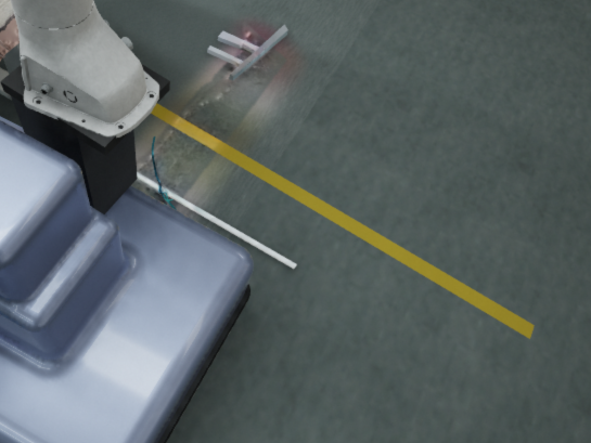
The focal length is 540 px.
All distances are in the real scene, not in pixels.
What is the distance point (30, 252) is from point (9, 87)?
27.2cm

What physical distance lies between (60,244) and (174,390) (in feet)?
1.214

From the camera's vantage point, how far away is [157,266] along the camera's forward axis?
1116 mm

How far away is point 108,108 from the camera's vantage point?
80.7cm

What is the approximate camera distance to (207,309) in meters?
1.099

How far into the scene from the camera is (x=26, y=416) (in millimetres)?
926

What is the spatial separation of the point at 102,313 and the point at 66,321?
12.4 centimetres

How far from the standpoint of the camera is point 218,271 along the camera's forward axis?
1143 millimetres

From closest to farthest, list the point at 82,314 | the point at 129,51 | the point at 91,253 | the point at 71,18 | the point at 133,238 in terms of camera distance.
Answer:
the point at 71,18 → the point at 129,51 → the point at 91,253 → the point at 82,314 → the point at 133,238

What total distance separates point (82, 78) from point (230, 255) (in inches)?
20.09

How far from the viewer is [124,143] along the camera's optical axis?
1.043m

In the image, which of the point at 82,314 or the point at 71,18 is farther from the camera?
the point at 82,314

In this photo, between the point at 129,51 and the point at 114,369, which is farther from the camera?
the point at 114,369

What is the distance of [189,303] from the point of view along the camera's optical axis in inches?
43.09

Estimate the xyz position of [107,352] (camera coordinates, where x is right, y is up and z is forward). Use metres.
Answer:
(-0.366, -0.254, 1.011)

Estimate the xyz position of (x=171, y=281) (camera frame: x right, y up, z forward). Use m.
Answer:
(-0.262, -0.125, 1.109)

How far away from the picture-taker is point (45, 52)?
0.757 m
